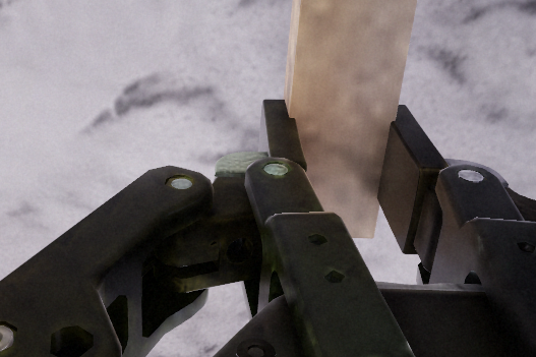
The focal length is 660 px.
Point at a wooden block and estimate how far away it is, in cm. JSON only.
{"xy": [347, 33], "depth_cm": 14.5}
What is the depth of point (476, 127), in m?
0.267
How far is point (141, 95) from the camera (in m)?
0.259
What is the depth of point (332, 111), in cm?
15.4
